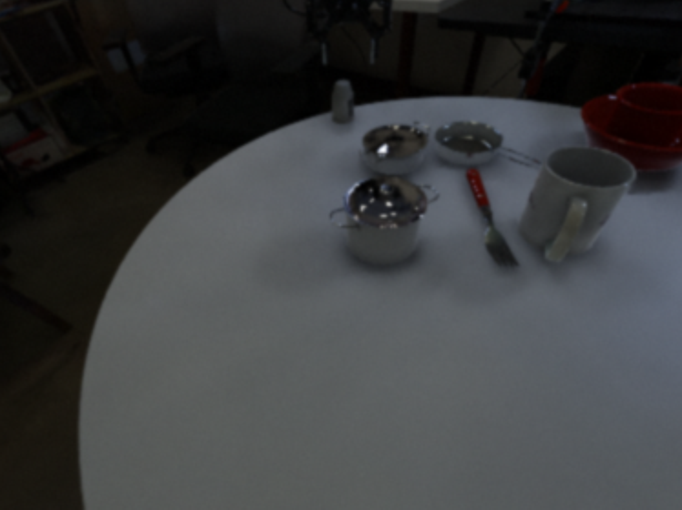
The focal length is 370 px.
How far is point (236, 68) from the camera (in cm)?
168.2
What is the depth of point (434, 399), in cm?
33.6
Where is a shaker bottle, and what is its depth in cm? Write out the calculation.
Location: (345, 97)
Endpoints: (343, 80), (343, 123)
Apparent span = 123 - 80 = 43 px
Physical span ~ 7.7 cm
Depth = focal length * physical span / apparent span = 370 * 7.7 / 43 = 66.3 cm
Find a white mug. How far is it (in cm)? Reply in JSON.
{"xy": [573, 177], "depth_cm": 43.9}
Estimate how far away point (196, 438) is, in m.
0.34
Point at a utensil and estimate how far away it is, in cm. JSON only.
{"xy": [496, 244], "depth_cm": 45.3}
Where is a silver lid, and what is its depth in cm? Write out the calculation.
Location: (363, 201)
Endpoints: (344, 202), (426, 202)
Apparent span = 426 - 344 = 82 px
Physical span ~ 9.3 cm
Depth = focal length * physical span / apparent span = 370 * 9.3 / 82 = 42.0 cm
